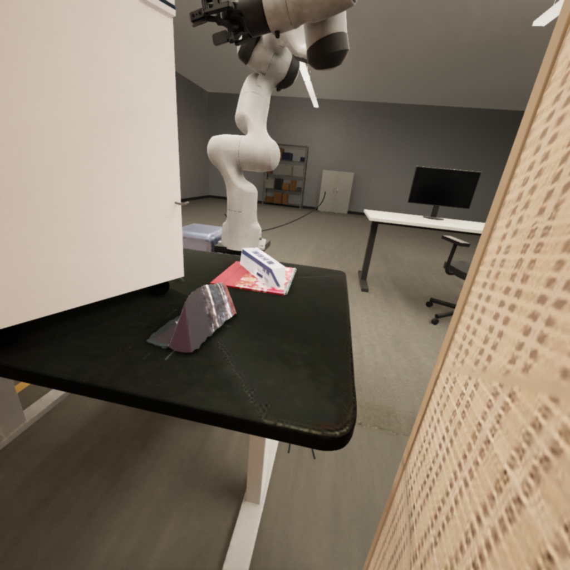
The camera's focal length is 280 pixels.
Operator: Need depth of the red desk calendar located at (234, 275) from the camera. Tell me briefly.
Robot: Somewhere near 827 millimeters.
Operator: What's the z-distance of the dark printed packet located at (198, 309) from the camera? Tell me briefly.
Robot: 521 millimeters.
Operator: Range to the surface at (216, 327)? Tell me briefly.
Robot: Depth: 546 millimeters.
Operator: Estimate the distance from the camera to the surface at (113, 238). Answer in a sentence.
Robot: It's 528 millimeters away.
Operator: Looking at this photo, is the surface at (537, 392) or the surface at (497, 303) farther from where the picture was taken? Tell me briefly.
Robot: Looks like the surface at (497, 303).
